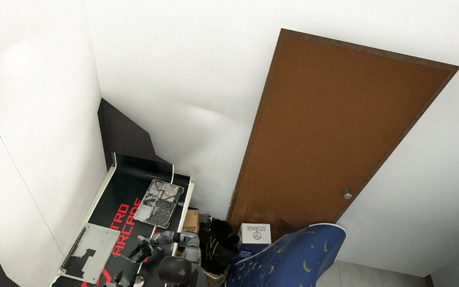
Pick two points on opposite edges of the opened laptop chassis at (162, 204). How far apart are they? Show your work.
Actual span: about 22.8 cm
Opposite edges: (144, 197), (175, 210)
Span in the image = sqrt((175 - 144)^2 + (210 - 197)^2) = 34 px
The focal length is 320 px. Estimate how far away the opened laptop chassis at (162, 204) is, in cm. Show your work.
Distance = focal length * actual span / span in the image = 320 * 22.8 / 34 = 214.6 cm
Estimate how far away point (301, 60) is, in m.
1.489
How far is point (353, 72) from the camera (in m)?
1.498
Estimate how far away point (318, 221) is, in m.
2.439
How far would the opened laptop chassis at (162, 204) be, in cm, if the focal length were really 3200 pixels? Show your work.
Distance = focal length * actual span / span in the image = 3200 * 22.8 / 34 = 2145.9 cm
